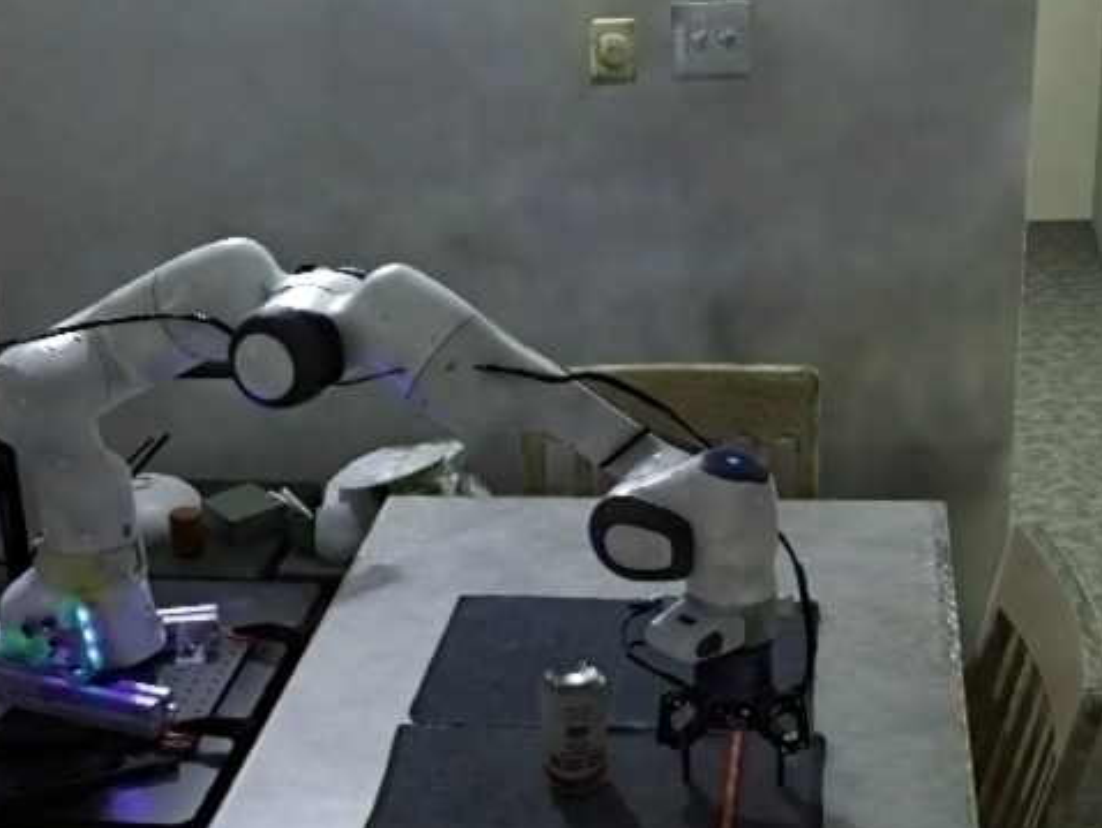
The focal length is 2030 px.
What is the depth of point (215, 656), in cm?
244.6
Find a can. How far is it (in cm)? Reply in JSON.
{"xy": [584, 757], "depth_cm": 204.2}
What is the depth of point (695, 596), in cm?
194.4
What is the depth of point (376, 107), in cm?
348.8
